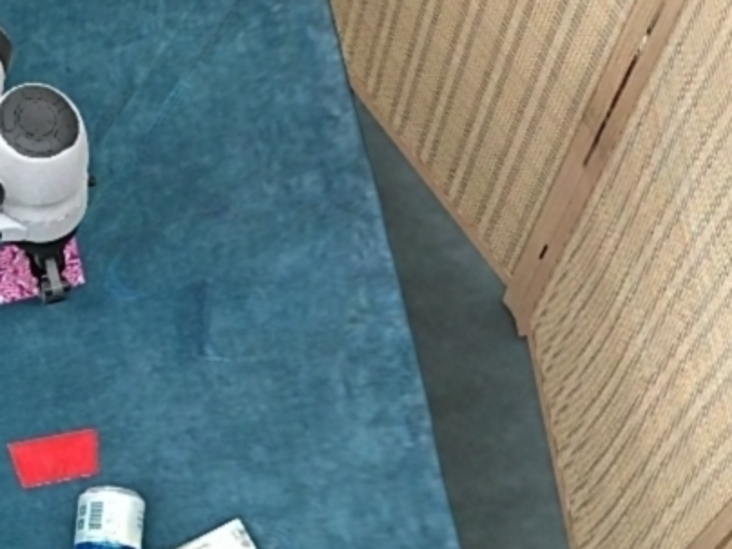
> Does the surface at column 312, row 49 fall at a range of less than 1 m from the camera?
No.
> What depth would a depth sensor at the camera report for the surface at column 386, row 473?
2.59 m.
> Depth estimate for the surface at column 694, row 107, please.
2.49 m.
